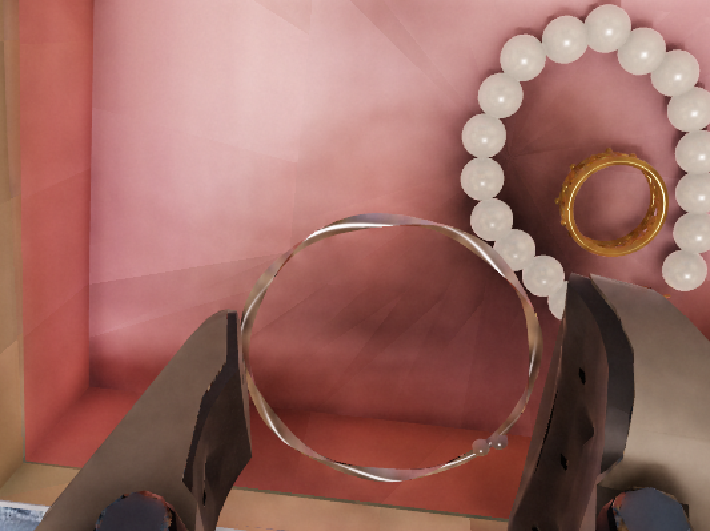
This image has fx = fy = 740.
[request] Give the straight-line distance between the gold ring at <585, 172> and the tool tip.
Options: 6.4cm | 4.5cm | 9.1cm | 3.2cm
[reply] 6.4cm
[request] Project the fingertip-to-white pearl bracelet at <701, 236> vector onto the approach axis: how long is it?
Options: 2.0cm | 4.4cm | 3.0cm
[reply] 4.4cm
[request] Operator question: is the white pearl bracelet at <701, 236> on the right of the gripper?
Options: No | Yes
[reply] Yes
